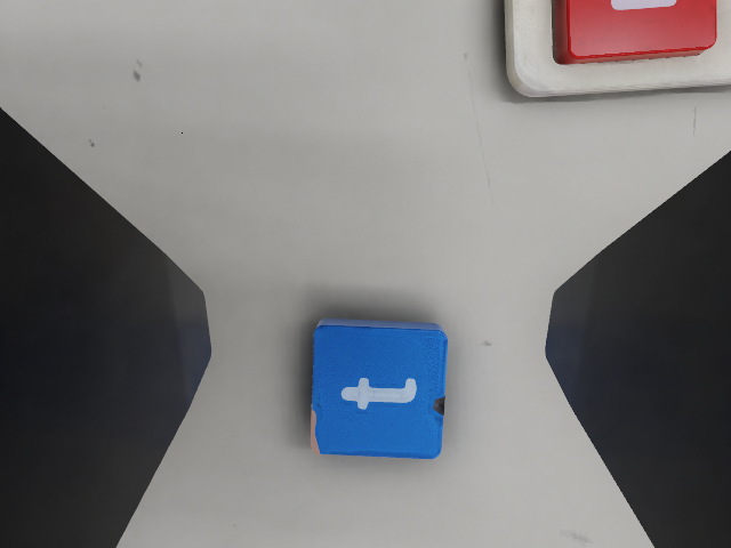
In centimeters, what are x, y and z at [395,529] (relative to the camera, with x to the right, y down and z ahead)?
(0.8, 6.7, 15.5)

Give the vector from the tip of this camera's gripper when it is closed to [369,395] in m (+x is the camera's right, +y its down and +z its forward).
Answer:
(-0.001, 0.022, 0.048)

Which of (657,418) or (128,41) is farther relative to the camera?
(128,41)

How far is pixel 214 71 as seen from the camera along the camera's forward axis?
0.469 feet

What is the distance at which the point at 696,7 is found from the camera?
127mm

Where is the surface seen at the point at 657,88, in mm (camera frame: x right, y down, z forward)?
(68, -44, 139)

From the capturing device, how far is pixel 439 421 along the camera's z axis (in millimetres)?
142

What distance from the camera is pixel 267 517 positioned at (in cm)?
15.6

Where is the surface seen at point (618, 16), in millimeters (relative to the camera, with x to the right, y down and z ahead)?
(54, -55, 127)

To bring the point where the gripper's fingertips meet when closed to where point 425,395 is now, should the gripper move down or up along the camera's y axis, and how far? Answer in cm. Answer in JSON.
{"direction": "down", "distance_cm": 2.2}

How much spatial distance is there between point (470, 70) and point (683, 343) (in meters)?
0.102

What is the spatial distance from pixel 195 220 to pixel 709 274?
0.120 m

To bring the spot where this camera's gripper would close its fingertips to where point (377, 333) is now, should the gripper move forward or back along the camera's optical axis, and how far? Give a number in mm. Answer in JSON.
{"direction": "forward", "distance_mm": 46}

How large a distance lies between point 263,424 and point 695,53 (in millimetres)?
134

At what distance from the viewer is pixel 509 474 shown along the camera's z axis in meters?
0.153

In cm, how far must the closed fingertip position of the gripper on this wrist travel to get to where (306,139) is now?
6.6

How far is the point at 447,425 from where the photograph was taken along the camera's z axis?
152mm

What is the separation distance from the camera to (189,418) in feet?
0.503

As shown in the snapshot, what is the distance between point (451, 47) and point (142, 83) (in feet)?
0.246

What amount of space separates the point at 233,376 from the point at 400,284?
0.160ft

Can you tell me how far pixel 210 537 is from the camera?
0.157 meters

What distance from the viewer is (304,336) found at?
0.150 metres

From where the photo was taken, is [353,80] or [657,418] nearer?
[657,418]

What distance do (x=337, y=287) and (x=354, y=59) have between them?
0.181 feet

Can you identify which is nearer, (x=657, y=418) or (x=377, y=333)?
(x=657, y=418)
